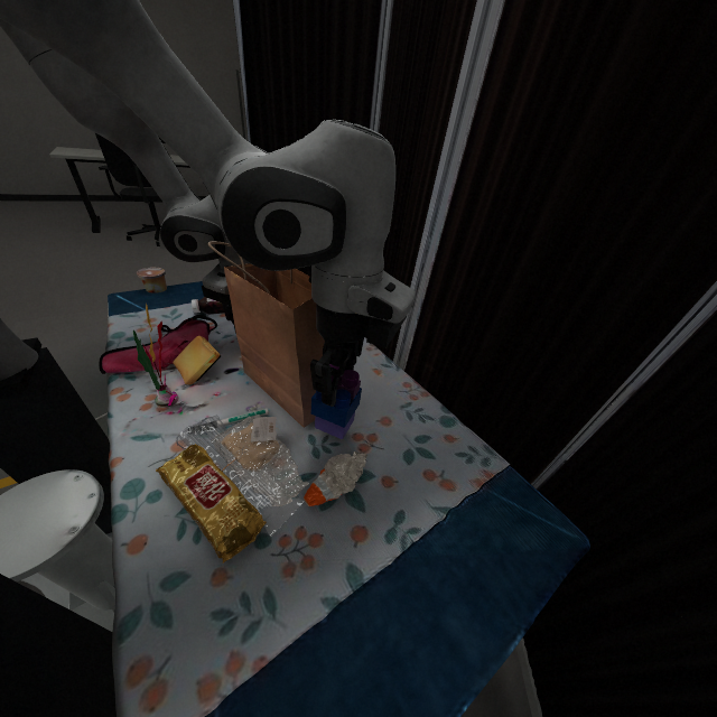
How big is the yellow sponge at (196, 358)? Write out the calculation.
Real size: about 9.4 cm
Opposite edges: (181, 374), (210, 345)
Size in the image = sqrt((210 - 181)^2 + (374 - 345)^2) = 41 px
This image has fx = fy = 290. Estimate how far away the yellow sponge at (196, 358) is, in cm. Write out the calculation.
Distance from the camera = focal length * real size / size in the image = 290 * 9.4 / 41 = 66.5 cm
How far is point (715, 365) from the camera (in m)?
0.470
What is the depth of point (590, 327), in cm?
62.3
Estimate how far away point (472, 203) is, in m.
0.652
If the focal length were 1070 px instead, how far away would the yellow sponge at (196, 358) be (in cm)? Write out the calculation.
Distance from the camera = focal length * real size / size in the image = 1070 * 9.4 / 41 = 245.3 cm
